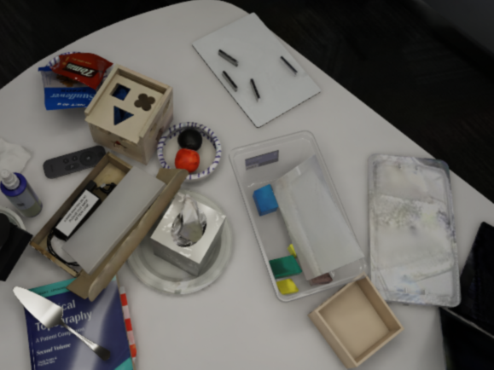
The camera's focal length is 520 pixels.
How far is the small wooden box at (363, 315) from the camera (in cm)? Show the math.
Physical span ≈ 14.5 cm
Edges: (327, 343), (385, 300)
Span in pixels = √((385 − 327)² + (343 − 300)²) = 72 px
Distance from the camera = focal length × physical span ÷ span in pixels = 520 × 14.5 ÷ 72 = 104.7 cm
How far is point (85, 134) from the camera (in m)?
1.24
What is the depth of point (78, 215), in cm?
111.2
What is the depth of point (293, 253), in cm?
112.1
